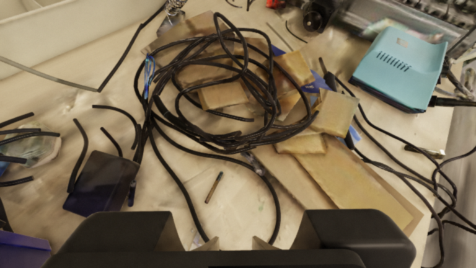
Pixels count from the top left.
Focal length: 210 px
1. Is the light blue soldering station at (406, 74) on the gripper's right or left side? Tell me briefly.
Confirmed: right.
2. gripper has to go right for the thin rod?
no
3. Calculate the gripper-frame translation, excluding approach, that aligns the gripper with point (48, 118). In millimeters, please. Tell me briefly.
Just 265 millimetres to the left and 26 millimetres up.
4. Tool tip moves 51 millimetres along its heading. Still short of the thin rod afterwards?
yes
5. Could you work out how far sideways the hand needs to shift to line up with point (239, 36)? In millimeters, please. Tell me briefly.
8 millimetres to the right, roughly.
6. Is point (163, 92) leftward or rightward of the gripper? Tell me briefly.
I'd say left.
7. 350 millimetres forward along the gripper axis — would that still leave it short of point (239, 36)?
no
